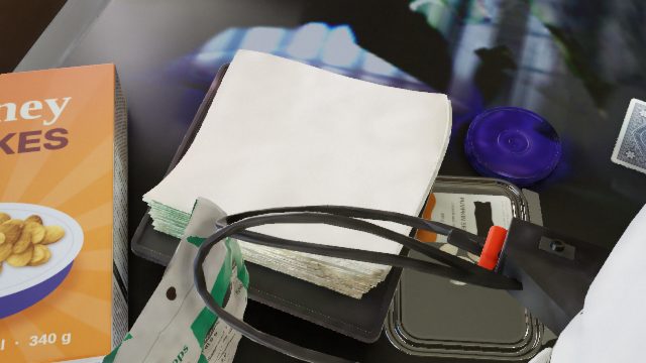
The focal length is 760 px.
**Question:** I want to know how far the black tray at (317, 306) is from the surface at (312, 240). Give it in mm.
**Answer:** 55 mm

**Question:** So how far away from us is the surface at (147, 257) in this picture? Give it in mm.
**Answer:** 585 mm

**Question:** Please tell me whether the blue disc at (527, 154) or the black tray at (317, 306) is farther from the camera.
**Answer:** the blue disc

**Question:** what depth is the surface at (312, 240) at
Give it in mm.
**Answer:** 539 mm

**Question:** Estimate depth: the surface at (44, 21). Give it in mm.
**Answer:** 1679 mm

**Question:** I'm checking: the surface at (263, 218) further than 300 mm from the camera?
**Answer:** yes

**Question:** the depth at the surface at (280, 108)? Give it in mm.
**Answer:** 614 mm

